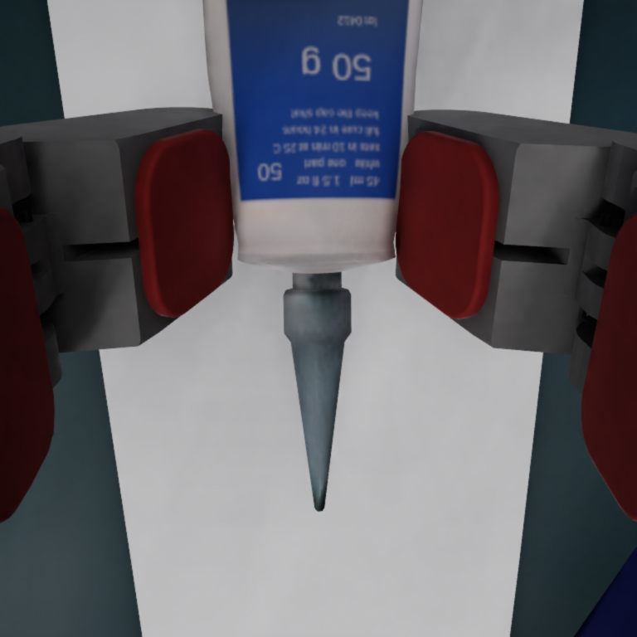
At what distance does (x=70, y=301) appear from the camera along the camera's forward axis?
0.340ft

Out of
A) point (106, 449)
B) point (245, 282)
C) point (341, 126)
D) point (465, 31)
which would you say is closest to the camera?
point (341, 126)

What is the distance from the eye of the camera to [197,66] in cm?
18.3

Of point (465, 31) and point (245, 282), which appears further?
point (245, 282)

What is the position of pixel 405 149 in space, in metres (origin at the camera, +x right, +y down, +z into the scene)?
(0.017, -0.032, 0.124)

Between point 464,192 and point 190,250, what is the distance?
0.049m

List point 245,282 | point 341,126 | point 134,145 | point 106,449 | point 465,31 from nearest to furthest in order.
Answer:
1. point 134,145
2. point 341,126
3. point 465,31
4. point 245,282
5. point 106,449

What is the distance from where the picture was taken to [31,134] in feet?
0.326

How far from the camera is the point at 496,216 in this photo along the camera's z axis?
103mm

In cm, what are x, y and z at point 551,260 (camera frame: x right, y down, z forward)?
(3.8, -0.9, 10.4)

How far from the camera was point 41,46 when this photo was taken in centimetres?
18.4

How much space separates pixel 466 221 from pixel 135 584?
207mm

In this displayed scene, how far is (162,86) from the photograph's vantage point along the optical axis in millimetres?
185

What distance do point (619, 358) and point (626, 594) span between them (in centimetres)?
69.8

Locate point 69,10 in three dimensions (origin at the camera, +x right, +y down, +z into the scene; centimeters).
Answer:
(-6.8, -8.5, 17.7)

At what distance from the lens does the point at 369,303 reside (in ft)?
0.688

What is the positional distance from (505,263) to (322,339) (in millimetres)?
41

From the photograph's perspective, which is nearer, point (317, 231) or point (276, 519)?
point (317, 231)

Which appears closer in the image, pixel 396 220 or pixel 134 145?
pixel 134 145

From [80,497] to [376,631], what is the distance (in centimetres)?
12.8

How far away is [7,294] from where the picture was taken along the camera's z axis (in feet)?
0.221

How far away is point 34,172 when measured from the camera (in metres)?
0.095

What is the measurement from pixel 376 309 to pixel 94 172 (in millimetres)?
127
